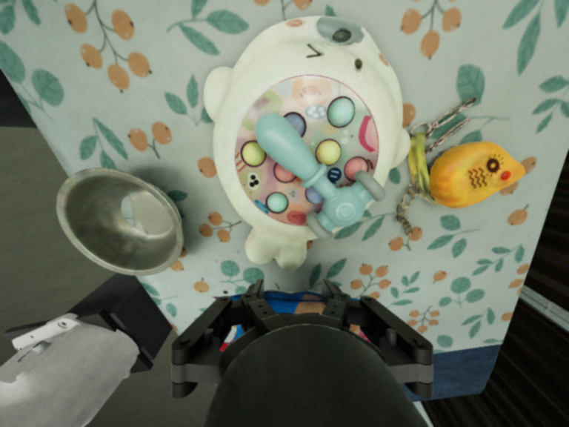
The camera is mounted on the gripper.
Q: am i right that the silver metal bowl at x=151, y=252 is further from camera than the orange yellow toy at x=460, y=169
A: Yes
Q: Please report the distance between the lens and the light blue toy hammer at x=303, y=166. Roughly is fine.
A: 0.15 m
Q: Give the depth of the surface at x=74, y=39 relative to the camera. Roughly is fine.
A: 0.18 m
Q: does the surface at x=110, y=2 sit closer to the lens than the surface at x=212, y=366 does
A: No
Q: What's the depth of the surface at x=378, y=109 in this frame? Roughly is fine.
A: 0.16 m
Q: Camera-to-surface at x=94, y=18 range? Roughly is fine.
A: 0.17 m
